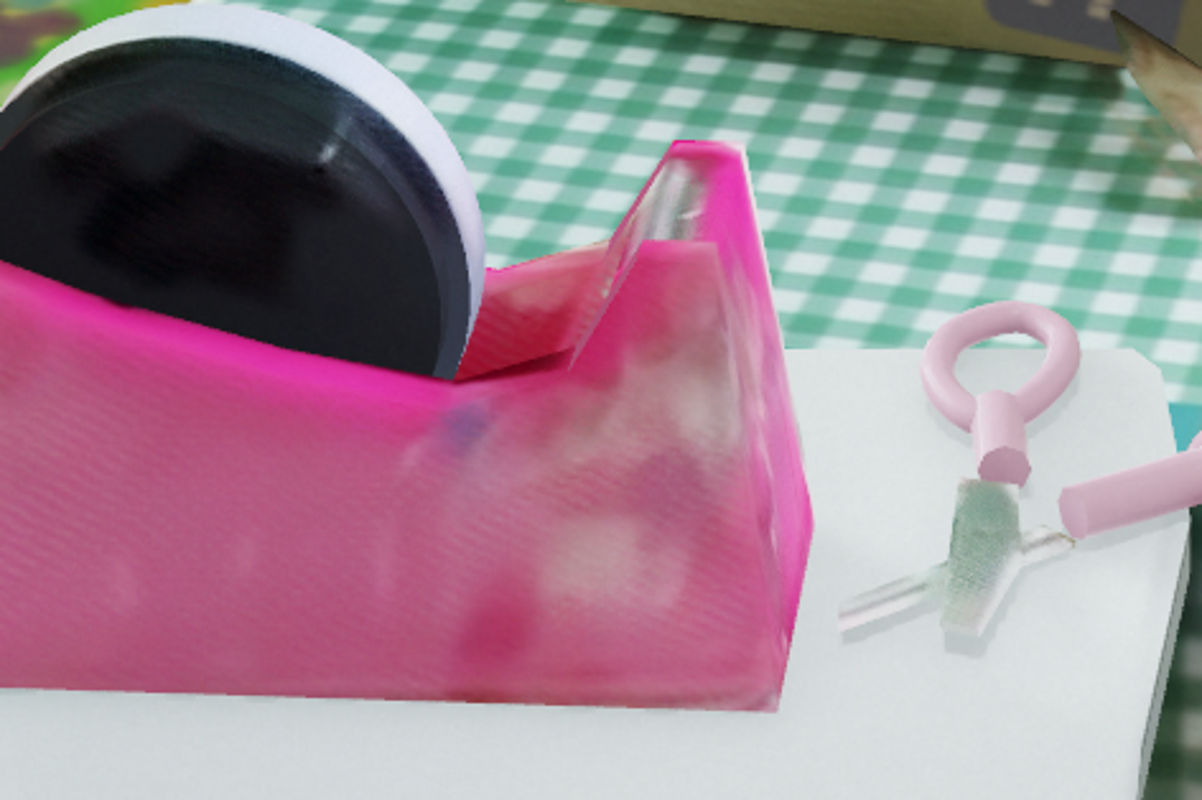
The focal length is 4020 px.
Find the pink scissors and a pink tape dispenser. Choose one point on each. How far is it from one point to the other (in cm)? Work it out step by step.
Pink scissors: pixel (989, 569), depth ≈ 69.6 cm
Pink tape dispenser: pixel (380, 508), depth ≈ 65.8 cm
Difference in the image plane ≈ 10.1 cm
Depth difference = 69.6 - 65.8 = 3.8 cm
Distance = √(difference in the image plane² + depth difference²) = √(10.1² + 3.8²) = 10.8 cm
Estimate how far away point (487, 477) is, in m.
0.655
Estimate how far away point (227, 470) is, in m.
0.658
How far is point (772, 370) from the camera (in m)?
0.687
